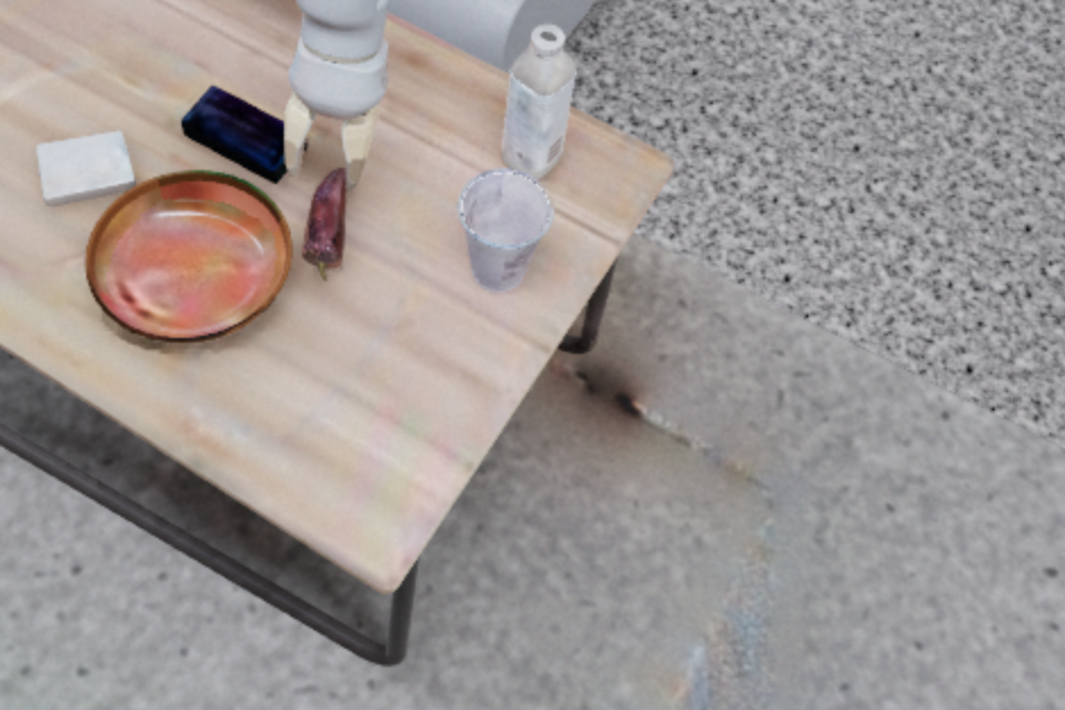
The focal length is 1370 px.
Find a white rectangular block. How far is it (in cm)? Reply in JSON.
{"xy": [94, 171], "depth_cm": 149.7}
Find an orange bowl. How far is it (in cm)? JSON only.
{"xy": [214, 243], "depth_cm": 146.7}
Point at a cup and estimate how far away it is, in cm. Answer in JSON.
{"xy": [507, 205], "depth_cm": 145.0}
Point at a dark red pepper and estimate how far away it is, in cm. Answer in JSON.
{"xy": [328, 214], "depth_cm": 146.6}
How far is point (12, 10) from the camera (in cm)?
163.8
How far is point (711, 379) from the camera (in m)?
1.952
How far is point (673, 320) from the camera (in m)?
2.002
